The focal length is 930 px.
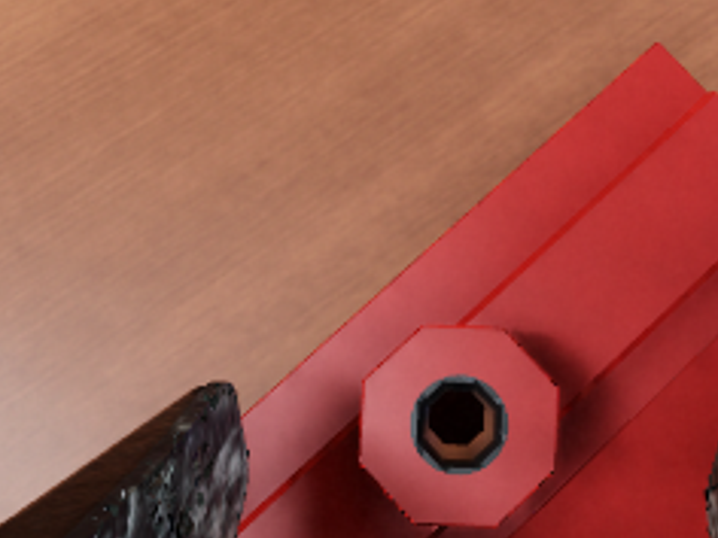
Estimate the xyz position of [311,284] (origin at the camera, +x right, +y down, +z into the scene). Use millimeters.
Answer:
(-7, 2, 156)

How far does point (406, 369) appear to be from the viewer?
0.341 ft

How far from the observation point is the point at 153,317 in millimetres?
159

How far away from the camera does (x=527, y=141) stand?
0.154m

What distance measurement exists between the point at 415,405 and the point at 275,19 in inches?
3.53

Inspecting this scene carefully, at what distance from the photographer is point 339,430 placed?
12.1cm

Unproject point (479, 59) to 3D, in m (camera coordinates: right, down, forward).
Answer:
(0.021, -0.036, 0.159)

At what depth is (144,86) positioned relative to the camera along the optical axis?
0.169m

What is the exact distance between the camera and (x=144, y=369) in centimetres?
15.7

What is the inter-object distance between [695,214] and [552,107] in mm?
44

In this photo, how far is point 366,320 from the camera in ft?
0.401

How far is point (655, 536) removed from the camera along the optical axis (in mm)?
121

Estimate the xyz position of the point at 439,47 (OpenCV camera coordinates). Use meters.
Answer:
(0.014, -0.039, 0.161)

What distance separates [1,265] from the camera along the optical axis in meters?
0.166
